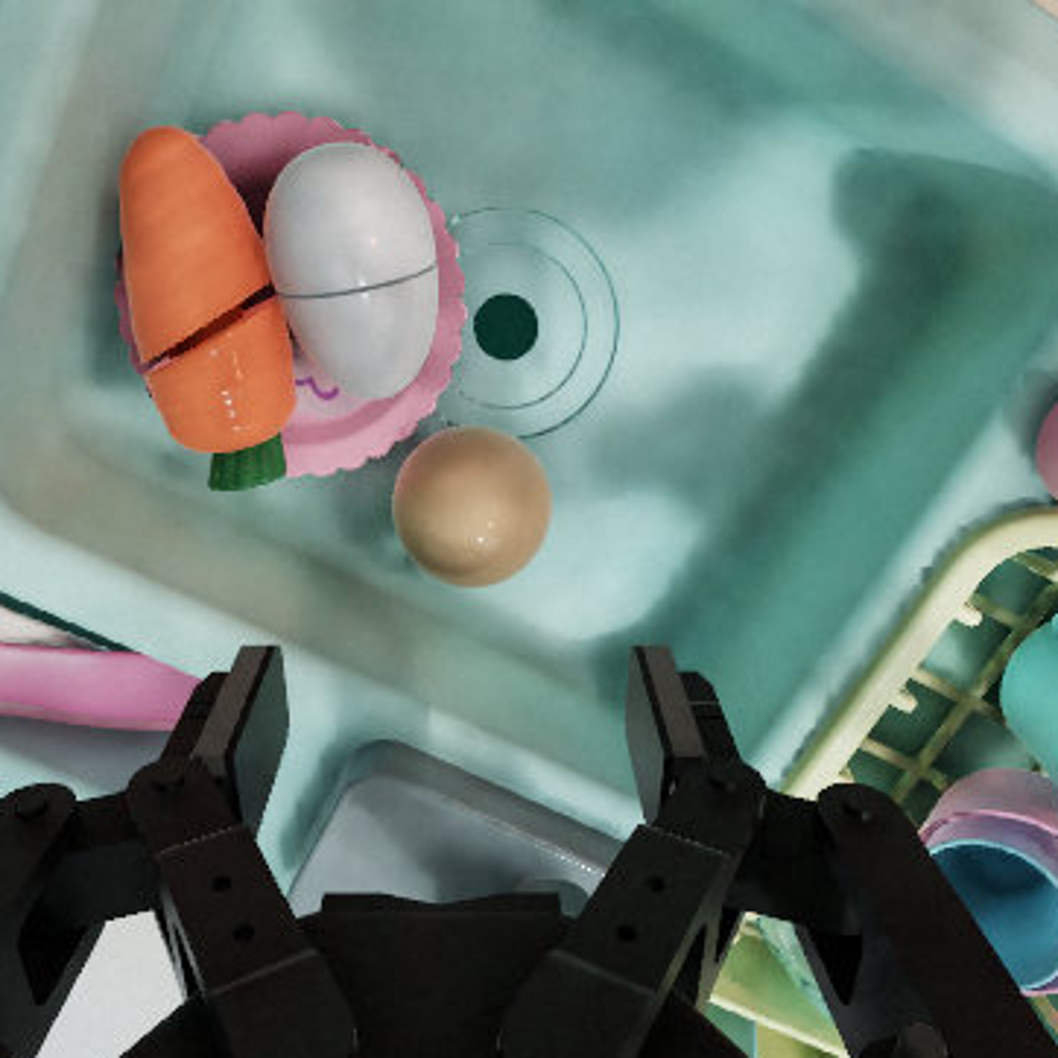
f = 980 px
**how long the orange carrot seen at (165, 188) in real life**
Around 8.5 cm.

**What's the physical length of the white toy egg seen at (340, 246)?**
Around 5.9 cm.

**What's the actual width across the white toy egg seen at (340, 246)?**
Around 3.8 cm.

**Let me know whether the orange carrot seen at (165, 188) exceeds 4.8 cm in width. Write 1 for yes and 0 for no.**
0

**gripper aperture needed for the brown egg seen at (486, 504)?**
Around 4.2 cm.

